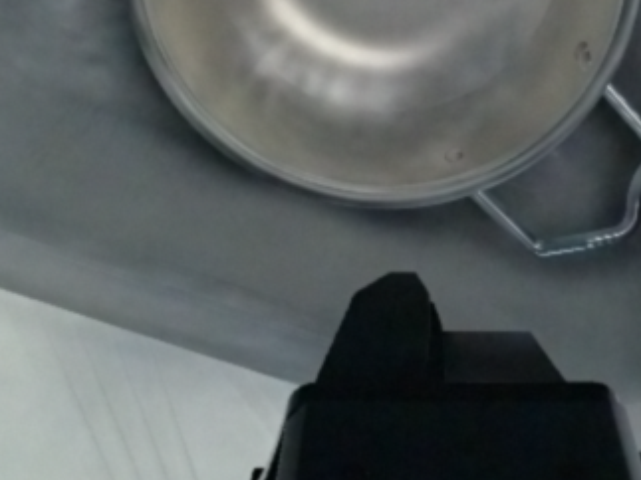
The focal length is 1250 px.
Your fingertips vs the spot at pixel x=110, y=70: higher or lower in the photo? lower
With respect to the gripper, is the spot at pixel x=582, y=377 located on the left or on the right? right
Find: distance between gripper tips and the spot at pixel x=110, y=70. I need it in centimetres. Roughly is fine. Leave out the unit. 12
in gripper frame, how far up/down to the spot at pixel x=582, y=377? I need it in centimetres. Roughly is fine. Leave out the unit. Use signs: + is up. -3
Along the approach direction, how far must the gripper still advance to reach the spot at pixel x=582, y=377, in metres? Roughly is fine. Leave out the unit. 0.05
